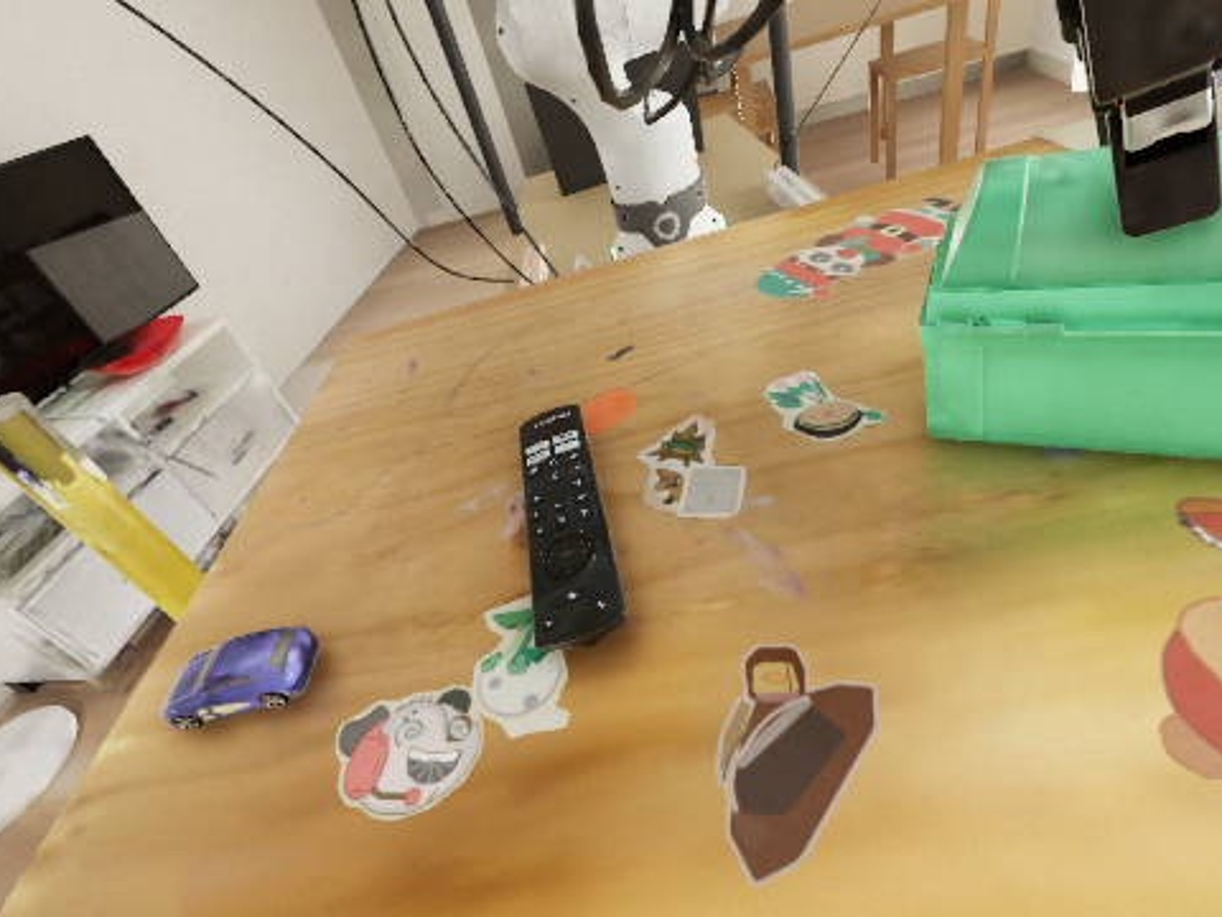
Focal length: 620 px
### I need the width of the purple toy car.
about 31 millimetres

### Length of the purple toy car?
about 64 millimetres

